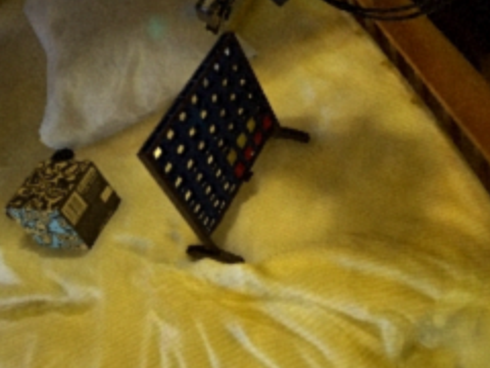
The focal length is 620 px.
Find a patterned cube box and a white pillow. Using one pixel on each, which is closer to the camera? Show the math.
Patterned cube box: at (70, 191), depth ≈ 104.1 cm
White pillow: at (137, 29), depth ≈ 126.9 cm
Depths: 104.1 < 126.9
Closer: patterned cube box
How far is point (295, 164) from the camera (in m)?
1.053
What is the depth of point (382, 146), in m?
1.003
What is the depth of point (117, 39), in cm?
126.3
